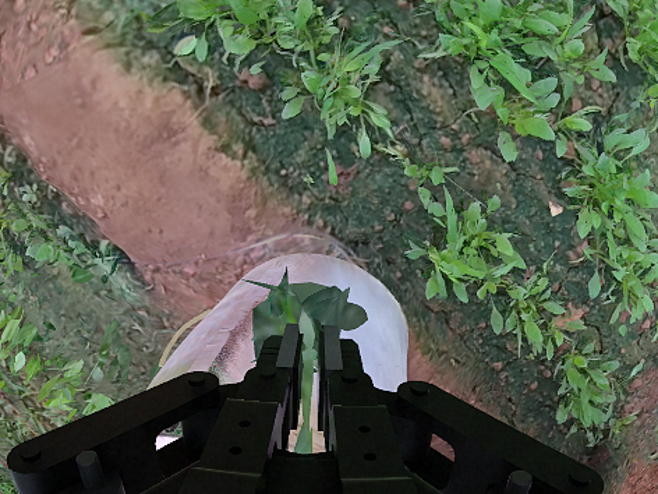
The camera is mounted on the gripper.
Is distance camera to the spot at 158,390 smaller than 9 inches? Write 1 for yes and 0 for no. 1
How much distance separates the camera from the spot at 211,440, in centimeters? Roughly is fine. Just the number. 8
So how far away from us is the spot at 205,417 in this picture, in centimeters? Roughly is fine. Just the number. 10
